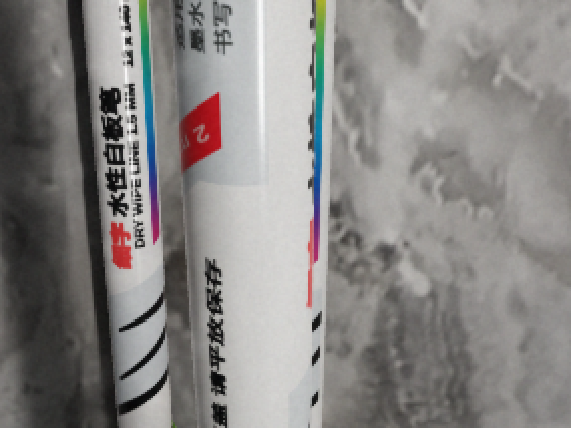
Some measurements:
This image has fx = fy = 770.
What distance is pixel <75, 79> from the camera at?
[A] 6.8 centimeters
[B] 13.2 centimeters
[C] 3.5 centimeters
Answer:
[B] 13.2 centimeters
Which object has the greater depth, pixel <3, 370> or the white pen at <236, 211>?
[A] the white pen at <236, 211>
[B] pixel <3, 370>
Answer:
[B] pixel <3, 370>
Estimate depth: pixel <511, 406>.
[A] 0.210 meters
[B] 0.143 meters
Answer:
[B] 0.143 meters
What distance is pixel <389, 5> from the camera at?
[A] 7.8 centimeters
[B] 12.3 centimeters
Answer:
[B] 12.3 centimeters
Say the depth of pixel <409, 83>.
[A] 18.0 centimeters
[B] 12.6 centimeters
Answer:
[B] 12.6 centimeters
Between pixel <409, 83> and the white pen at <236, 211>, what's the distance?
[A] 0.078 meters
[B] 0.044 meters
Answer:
[A] 0.078 meters
